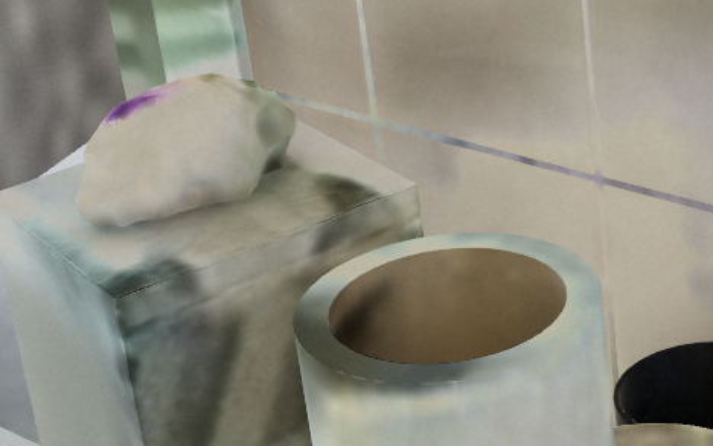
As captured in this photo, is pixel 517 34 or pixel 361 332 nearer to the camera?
pixel 361 332

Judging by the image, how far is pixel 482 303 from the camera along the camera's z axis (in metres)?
0.376

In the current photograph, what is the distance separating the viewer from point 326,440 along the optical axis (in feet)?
1.146

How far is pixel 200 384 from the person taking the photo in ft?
2.242

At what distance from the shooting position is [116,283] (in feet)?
2.184

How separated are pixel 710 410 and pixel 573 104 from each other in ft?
0.387

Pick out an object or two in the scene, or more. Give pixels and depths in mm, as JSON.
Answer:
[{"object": "tall whitish cylinder", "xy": [462, 434], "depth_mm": 334}]

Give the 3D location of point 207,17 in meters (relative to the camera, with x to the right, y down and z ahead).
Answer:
(-0.061, -0.084, 0.834)

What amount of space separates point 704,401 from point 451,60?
160mm

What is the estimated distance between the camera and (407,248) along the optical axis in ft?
1.228

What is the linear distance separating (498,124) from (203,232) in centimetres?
12.4

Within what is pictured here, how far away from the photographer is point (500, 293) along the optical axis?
373 millimetres

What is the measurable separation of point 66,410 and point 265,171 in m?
0.115

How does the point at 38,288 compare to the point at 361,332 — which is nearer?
the point at 361,332

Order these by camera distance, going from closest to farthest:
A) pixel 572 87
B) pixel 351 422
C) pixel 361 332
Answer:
pixel 351 422
pixel 361 332
pixel 572 87

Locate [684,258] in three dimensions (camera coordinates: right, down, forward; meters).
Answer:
(0.115, 0.012, 0.708)

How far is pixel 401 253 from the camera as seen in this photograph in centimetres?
37.3

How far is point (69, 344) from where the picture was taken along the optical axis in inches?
28.14
